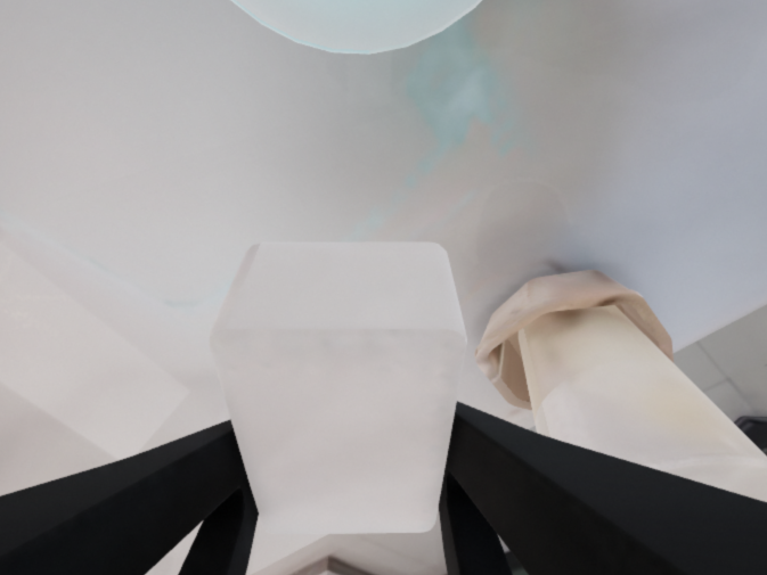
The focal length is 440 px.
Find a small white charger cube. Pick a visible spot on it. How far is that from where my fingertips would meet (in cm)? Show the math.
Where the fingertips would meet: pixel (348, 436), depth ≈ 8.6 cm
Small white charger cube: pixel (380, 375), depth ≈ 5.7 cm
Forward = object depth − fingertip depth = 5.7 − 8.6 = -2.9 cm
Right of the fingertips ≈ 0.6 cm
Down from the fingertips ≈ -1.6 cm
Distance = √(forward² + right² + down²) = √((-2.9)² + 0.6² + (-1.6)²) = 3.4 cm
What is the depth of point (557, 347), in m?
0.23
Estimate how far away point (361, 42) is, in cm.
8.3
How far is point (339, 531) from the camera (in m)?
0.08
